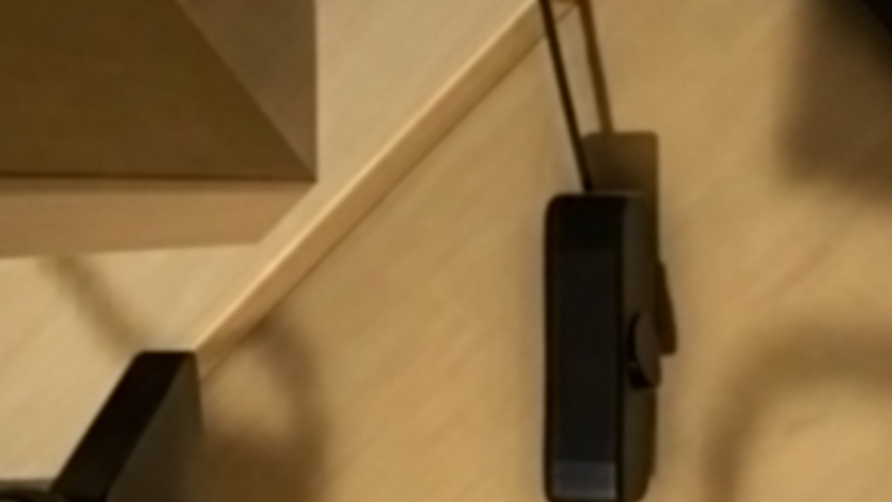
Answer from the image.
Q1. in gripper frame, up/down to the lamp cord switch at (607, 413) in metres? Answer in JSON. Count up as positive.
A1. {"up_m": -0.043}

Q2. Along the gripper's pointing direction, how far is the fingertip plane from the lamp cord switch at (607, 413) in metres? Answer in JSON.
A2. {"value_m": 0.076}

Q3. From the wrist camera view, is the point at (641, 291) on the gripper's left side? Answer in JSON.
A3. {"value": false}

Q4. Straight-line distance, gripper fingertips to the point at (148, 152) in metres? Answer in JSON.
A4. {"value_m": 0.101}

